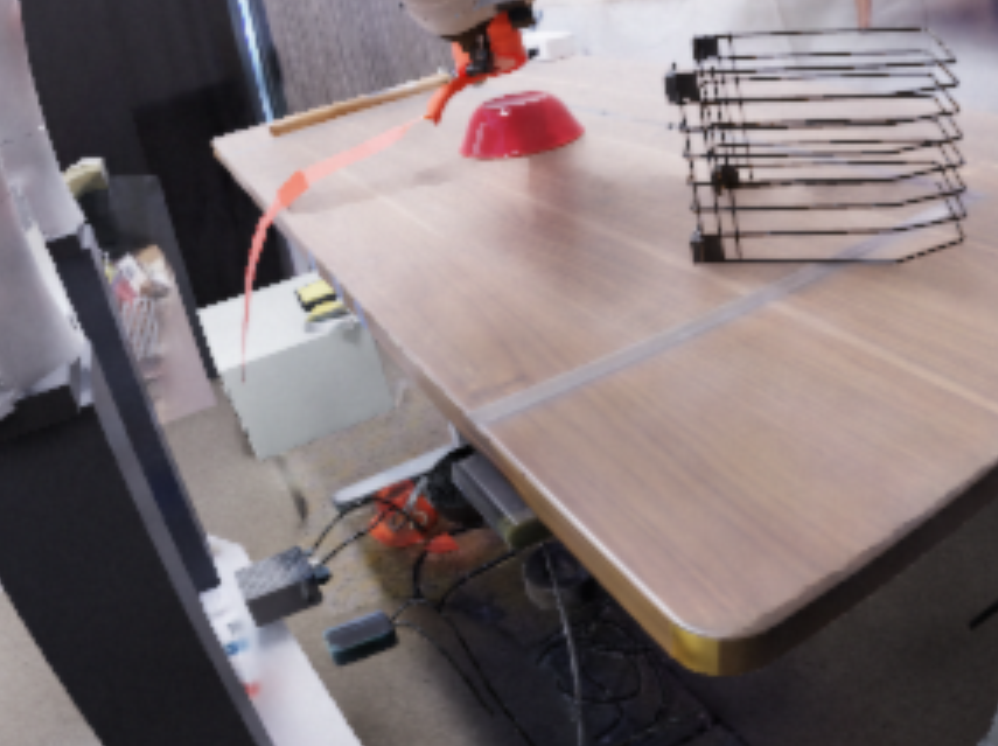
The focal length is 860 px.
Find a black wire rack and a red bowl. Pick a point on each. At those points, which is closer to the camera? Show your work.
Black wire rack: pixel (709, 253), depth ≈ 61.6 cm
Red bowl: pixel (502, 120), depth ≈ 102.8 cm
Comparison: 61.6 < 102.8
Closer to the camera: black wire rack
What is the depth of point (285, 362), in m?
2.13
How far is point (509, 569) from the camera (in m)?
1.60
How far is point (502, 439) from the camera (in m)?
0.47
